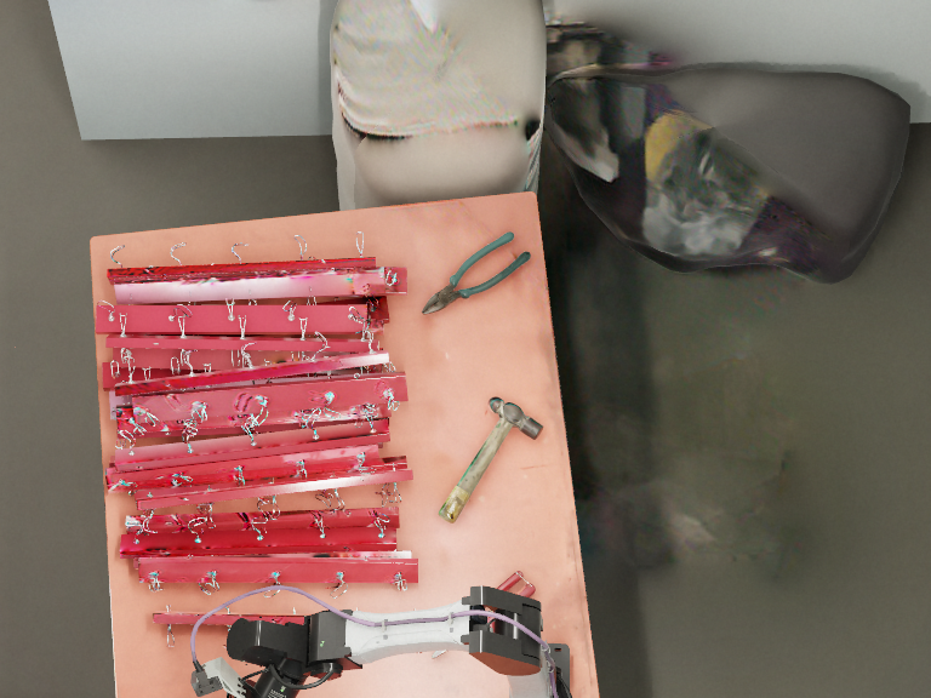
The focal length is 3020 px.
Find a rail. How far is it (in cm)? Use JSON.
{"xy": [287, 282], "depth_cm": 452.9}
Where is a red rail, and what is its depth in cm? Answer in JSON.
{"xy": [223, 573], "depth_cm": 439.1}
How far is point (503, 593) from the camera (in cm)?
396.0
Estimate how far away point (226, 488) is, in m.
4.423
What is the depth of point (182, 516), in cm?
443.1
